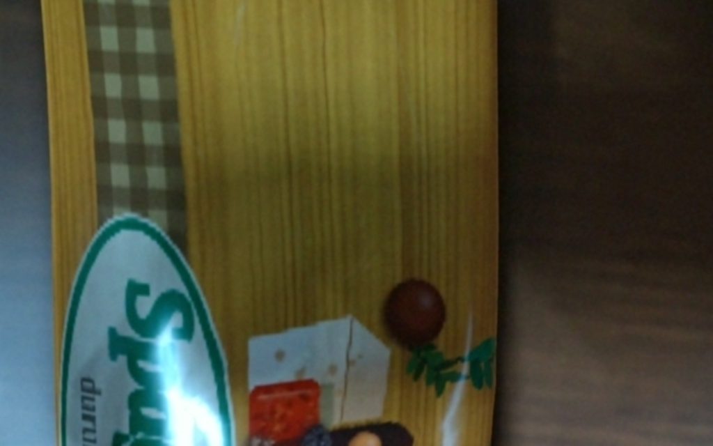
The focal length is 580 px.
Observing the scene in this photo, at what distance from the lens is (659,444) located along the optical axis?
5.25 inches

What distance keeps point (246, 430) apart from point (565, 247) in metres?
0.078

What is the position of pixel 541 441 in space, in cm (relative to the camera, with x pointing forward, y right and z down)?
(13.2, 4.2, 5.0)

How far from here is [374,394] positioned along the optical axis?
9.5 cm

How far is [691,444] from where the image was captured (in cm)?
13.4

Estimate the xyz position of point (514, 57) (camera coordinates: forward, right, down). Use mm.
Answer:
(125, 34, -36)

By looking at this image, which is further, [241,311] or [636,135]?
[636,135]

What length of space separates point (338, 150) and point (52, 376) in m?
0.086

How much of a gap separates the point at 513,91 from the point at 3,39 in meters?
0.108

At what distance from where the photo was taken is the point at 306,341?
0.093 metres

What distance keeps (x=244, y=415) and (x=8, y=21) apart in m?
0.095

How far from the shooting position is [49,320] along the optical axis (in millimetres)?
125

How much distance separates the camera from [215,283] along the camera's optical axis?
0.301 feet

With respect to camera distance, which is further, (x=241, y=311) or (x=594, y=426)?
(x=594, y=426)

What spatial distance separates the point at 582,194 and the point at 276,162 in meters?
0.073

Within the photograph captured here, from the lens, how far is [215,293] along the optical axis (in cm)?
9.2

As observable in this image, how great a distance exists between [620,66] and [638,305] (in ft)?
0.175

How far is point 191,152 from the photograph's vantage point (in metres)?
0.090

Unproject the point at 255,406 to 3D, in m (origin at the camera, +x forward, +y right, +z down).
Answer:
(0.094, -0.017, 0.030)

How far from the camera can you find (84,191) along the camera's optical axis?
9.4 centimetres

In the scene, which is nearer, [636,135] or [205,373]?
[205,373]
